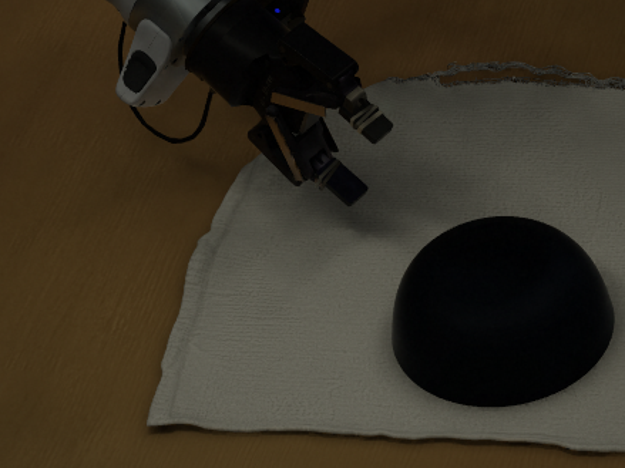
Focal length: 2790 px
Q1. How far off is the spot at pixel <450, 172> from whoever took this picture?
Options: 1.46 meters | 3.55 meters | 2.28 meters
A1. 2.28 meters

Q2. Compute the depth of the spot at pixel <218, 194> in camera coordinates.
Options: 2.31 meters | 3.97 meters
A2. 2.31 meters

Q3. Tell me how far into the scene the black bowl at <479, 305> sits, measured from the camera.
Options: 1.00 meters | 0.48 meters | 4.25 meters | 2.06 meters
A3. 2.06 meters

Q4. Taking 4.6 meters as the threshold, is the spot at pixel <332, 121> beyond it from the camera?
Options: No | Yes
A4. No

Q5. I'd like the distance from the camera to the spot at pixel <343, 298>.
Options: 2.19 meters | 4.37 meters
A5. 2.19 meters

